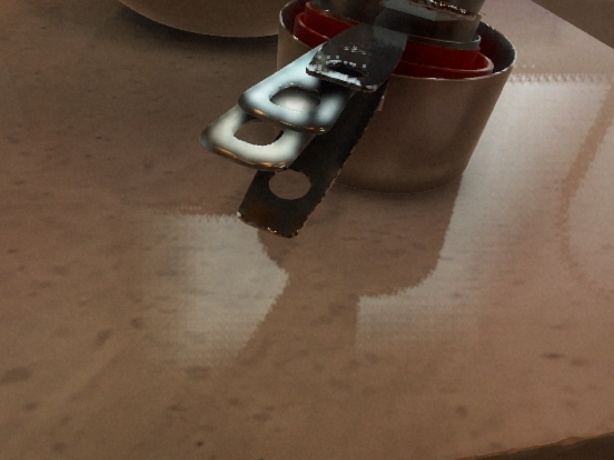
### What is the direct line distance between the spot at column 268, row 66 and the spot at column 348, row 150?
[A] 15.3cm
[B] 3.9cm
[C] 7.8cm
A

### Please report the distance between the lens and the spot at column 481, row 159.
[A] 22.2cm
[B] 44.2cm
A

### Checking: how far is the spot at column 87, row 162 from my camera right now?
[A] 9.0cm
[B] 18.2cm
B

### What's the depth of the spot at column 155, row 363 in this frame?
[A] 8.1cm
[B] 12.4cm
B

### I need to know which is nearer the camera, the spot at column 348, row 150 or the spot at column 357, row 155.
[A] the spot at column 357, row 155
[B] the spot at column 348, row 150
B

